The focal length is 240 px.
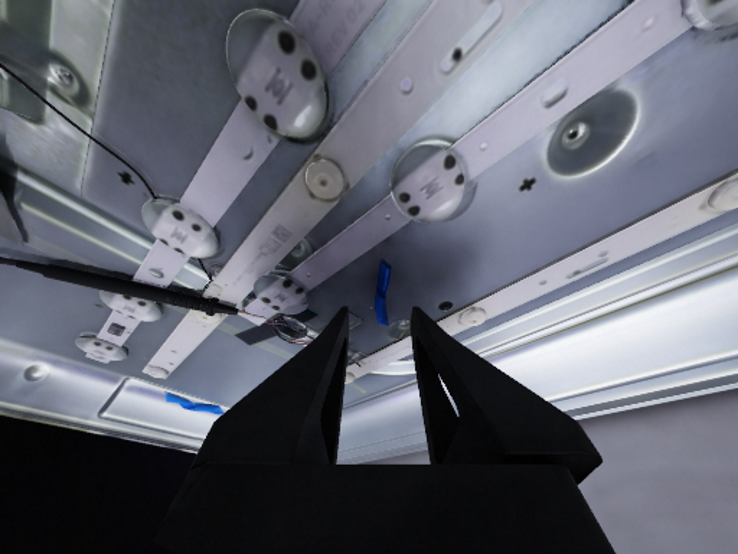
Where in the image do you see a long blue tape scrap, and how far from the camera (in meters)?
(382, 286), 0.120 meters

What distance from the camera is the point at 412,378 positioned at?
0.193 meters

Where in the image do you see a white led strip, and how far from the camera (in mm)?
(620, 241), 101 mm

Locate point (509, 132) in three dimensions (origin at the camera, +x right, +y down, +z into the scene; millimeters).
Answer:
(45, -46, 75)

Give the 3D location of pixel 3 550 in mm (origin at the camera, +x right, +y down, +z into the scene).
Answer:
(-512, 382, 330)

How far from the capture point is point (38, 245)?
114mm

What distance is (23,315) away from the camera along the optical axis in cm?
15.1

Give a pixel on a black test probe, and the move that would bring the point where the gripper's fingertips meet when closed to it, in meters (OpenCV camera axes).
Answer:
(136, 287), offset (-0.125, -0.015, -0.002)

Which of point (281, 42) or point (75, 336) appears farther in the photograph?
point (75, 336)

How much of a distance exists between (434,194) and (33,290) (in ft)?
0.737

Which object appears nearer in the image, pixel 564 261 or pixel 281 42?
pixel 281 42

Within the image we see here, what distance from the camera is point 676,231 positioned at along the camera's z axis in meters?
0.097

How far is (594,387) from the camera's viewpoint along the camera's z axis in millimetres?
142

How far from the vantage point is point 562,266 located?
0.363 feet

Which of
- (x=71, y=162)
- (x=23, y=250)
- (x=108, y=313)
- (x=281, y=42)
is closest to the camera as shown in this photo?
(x=281, y=42)

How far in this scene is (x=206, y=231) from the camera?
10.0 cm

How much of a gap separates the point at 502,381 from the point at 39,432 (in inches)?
28.42

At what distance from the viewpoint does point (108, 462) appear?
0.429 m

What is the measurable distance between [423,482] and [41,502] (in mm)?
689
